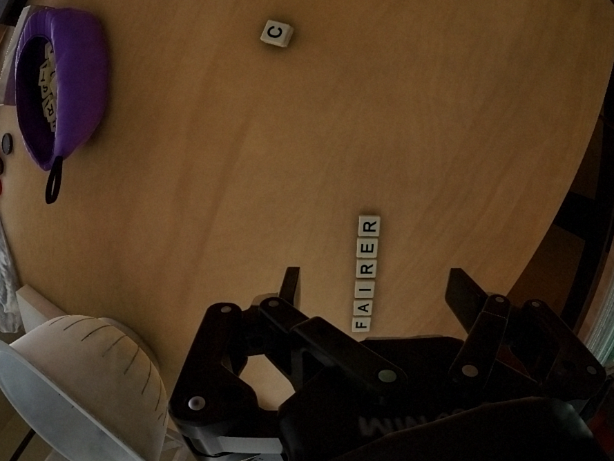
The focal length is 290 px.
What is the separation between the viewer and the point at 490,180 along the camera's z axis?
22.9 centimetres

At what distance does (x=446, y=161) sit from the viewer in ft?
0.747

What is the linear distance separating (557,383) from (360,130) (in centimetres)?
21.5

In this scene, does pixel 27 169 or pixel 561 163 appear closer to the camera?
pixel 561 163

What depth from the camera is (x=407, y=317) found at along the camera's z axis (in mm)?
280

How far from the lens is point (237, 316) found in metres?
0.104

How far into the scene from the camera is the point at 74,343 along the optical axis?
0.206 metres

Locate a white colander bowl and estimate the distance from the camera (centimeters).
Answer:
(135,429), 19.6 centimeters

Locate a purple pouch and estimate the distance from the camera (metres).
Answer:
[81,120], 0.197 metres

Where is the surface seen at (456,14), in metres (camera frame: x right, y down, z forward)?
(0.129, -0.192, 0.182)

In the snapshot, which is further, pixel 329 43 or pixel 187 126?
pixel 187 126

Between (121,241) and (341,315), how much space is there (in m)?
0.249

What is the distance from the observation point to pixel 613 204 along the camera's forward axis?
0.256 m

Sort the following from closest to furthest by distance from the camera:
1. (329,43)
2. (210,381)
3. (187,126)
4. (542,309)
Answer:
1. (210,381)
2. (542,309)
3. (329,43)
4. (187,126)

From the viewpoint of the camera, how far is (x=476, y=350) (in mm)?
73

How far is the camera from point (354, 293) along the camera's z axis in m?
0.271

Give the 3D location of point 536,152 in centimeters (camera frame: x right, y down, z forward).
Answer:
(22.3, -7.9, 21.5)

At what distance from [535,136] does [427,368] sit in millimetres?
264

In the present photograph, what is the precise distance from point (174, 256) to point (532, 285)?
1.446m
